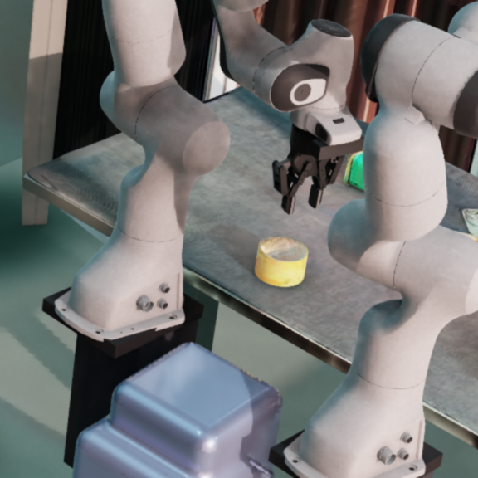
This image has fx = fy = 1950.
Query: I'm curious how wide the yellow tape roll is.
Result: To grasp the yellow tape roll, the gripper must open about 0.09 m.
